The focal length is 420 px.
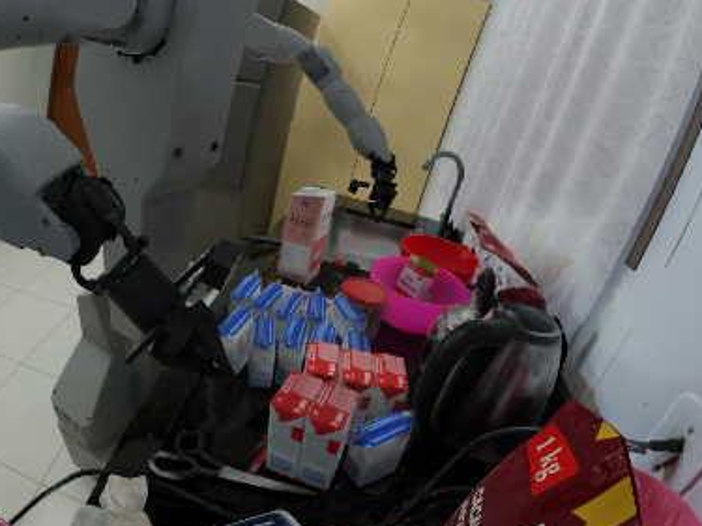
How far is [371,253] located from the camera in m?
1.542

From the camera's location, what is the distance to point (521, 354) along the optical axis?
0.435 meters

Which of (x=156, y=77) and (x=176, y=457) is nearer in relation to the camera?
(x=176, y=457)

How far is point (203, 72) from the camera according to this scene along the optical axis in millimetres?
744

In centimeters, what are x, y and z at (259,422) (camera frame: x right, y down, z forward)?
(-13.0, 20.7, 52.4)

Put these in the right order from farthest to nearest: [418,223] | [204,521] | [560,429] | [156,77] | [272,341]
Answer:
[418,223] → [156,77] → [272,341] → [204,521] → [560,429]

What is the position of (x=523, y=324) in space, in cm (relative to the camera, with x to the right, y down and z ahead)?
(19.9, 7.0, 44.8)

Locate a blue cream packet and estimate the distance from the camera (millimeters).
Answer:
(386,437), 438 millimeters

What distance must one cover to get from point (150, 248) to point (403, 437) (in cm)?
71.9

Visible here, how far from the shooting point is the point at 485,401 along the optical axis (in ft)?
1.489

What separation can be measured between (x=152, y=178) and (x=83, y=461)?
3.209 ft

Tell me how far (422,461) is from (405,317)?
0.984 ft

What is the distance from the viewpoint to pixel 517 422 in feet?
1.475

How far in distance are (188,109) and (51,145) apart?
47.7cm

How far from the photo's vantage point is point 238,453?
0.468 m

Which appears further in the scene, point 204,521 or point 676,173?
point 676,173

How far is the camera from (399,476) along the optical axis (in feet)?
1.581

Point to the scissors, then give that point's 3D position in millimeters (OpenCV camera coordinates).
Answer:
(264, 482), at (-110, 245, 427)

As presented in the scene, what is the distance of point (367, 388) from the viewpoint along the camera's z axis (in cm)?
47.0
